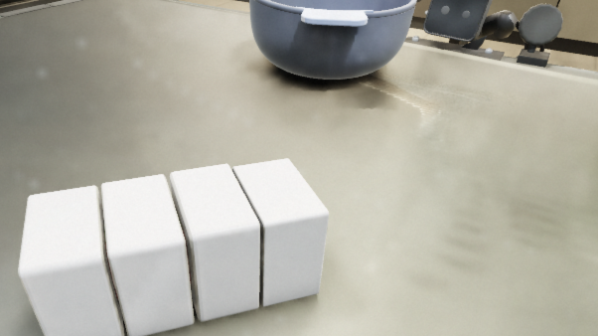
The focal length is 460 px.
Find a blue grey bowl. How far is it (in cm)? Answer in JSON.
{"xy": [334, 5], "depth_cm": 38.3}
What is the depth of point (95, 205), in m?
0.140
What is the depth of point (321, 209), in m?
0.141
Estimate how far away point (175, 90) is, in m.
0.312
